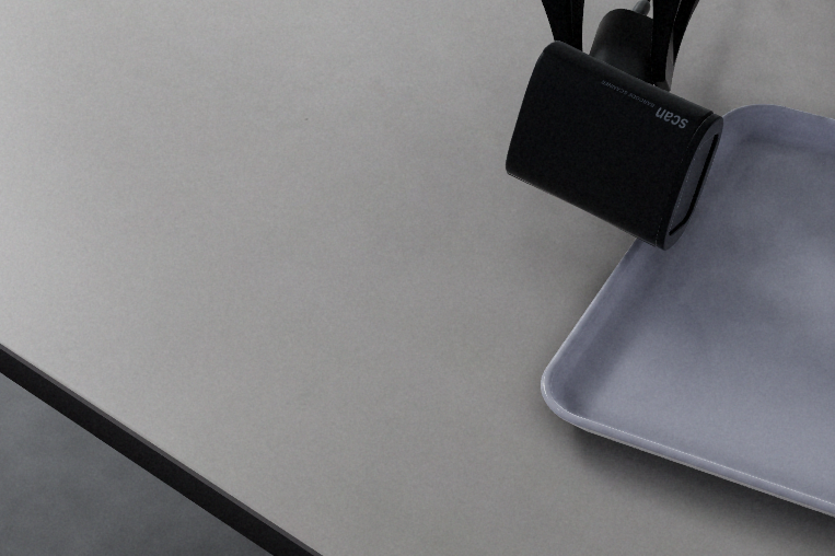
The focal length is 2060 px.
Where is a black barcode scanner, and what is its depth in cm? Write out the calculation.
Location: (645, 141)
Endpoints: (531, 72), (713, 163)
Size in the image = sqrt((713 - 531)**2 + (163 - 72)**2) = 203 px
Physical size ~ 9.7 cm
Depth = focal length * physical size / size in the image = 2060 * 9.7 / 203 = 98.4 cm
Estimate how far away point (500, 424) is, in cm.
95.4
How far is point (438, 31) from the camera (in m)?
1.212
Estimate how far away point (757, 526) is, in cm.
89.1
